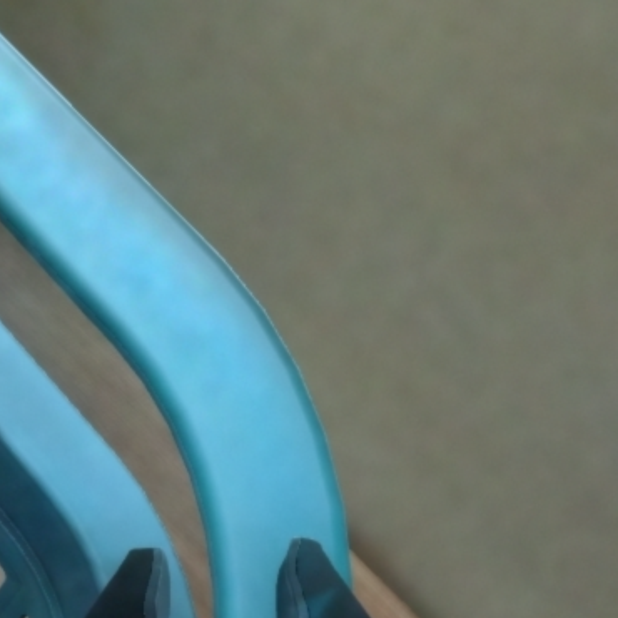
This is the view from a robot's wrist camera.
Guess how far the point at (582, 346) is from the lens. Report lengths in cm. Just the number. 38.6
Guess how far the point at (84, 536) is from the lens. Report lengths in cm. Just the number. 15.0
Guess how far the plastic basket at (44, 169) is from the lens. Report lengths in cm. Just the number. 11.7
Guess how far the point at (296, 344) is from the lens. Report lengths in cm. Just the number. 47.9
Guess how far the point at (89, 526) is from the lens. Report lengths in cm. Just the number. 15.2
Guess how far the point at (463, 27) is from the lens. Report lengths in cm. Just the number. 35.1
